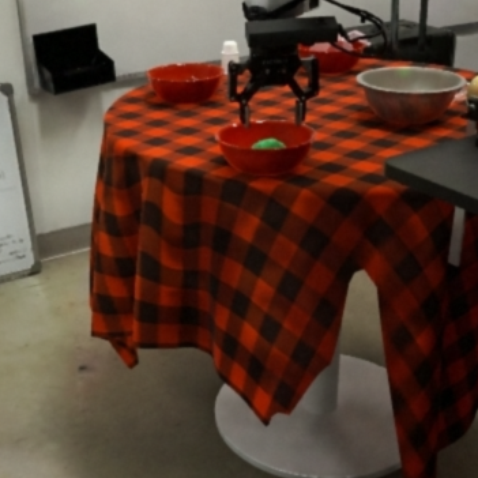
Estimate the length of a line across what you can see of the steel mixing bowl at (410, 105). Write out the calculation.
Real size ≈ 15.8 cm
Edges: (365, 95), (454, 95)
Apparent size = 454 − 365 = 89 px
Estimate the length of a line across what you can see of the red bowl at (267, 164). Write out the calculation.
Real size ≈ 13.9 cm
Edges: (220, 147), (310, 147)
Apparent size = 310 − 220 = 90 px
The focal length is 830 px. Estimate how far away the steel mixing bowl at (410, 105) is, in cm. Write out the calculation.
Distance = focal length × real size / apparent size = 830 × 15.8 / 89 = 147.3 cm
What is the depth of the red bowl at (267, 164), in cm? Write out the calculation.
Distance = focal length × real size / apparent size = 830 × 13.9 / 90 = 128.2 cm
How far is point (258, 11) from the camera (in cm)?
118.9
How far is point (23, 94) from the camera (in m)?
2.54
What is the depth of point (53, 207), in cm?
273.8
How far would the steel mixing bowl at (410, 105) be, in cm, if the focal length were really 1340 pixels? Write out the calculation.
Distance = focal length × real size / apparent size = 1340 × 15.8 / 89 = 237.9 cm
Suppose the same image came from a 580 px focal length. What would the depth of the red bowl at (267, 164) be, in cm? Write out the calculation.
Distance = focal length × real size / apparent size = 580 × 13.9 / 90 = 89.6 cm
